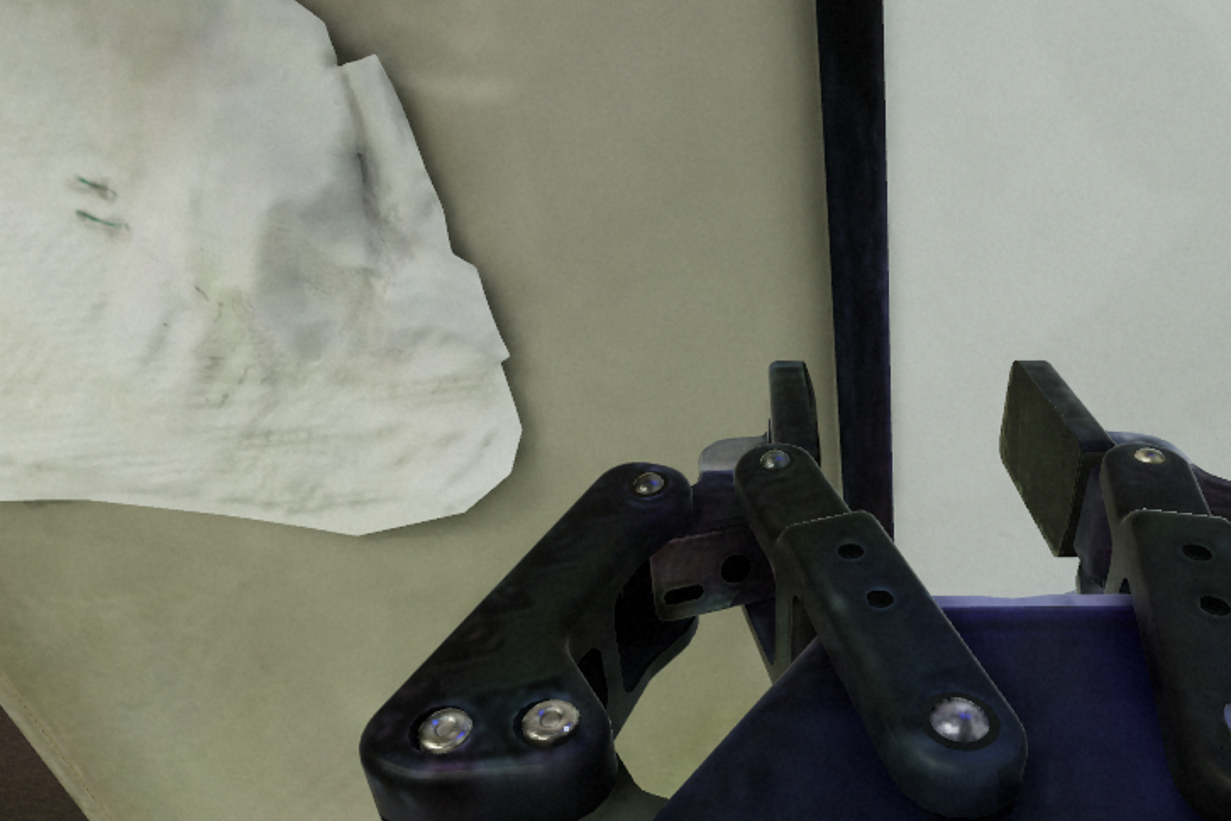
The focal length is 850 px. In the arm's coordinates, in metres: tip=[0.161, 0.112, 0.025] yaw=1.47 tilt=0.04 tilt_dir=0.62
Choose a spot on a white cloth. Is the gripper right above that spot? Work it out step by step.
White cloth: at (165, 166)
Going straight down, the gripper lands at: (832, 228)
Gap right in the picture ≈ -0.212 m
Gap up in the picture ≈ 0.021 m
Picture right, in the arm's axes = (cos(yaw), sin(yaw)) = (cos(1.47), sin(1.47)) = (0.101, 0.995)
Picture up, in the arm's axes = (-sin(yaw), cos(yaw)) = (-0.995, 0.101)
Move = gap right × picture right + gap up × picture up = -0.212 × (0.101, 0.995) + 0.021 × (-0.995, 0.101) = (-0.042, -0.209) m
New position = tip + move = (0.161, 0.112) + (-0.042, -0.209) = (0.119, -0.097) m
Distance to move = √((-0.042)² + (-0.209)²) = 0.213 m
Lined up (within 0.02 m)? 0.213 ≥ 0.02, so no
